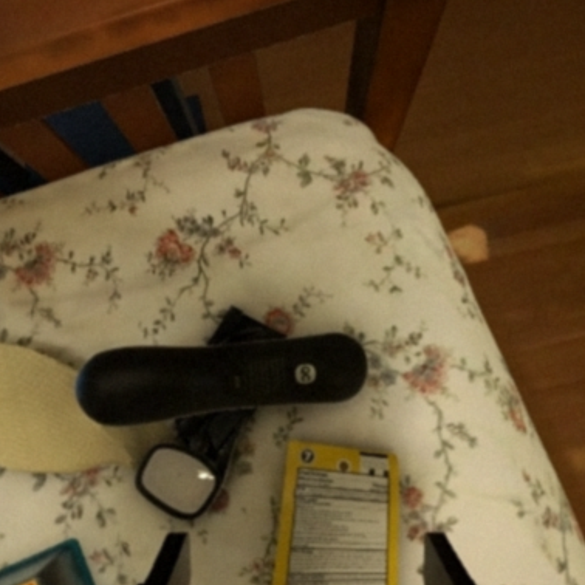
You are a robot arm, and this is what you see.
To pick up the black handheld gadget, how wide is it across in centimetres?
4.4
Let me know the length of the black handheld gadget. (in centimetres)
18.8
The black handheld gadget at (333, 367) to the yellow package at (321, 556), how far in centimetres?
12.2
